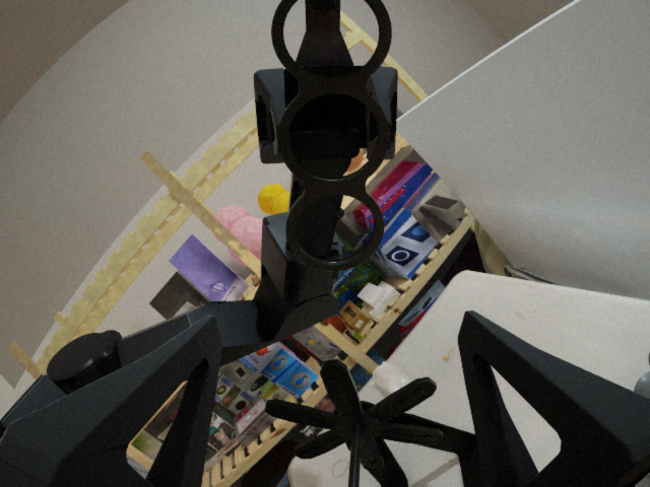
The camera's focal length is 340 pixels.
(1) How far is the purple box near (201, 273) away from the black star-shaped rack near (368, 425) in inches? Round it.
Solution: 33 inches
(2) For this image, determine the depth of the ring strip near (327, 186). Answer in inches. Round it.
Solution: 7 inches
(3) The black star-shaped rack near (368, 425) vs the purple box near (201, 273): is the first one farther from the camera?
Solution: Nope
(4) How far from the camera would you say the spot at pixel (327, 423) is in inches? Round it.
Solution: 16 inches
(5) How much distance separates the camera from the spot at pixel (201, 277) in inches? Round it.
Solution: 43 inches
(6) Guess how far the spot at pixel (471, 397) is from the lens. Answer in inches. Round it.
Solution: 4 inches
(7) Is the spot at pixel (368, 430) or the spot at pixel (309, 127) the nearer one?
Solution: The spot at pixel (309, 127)
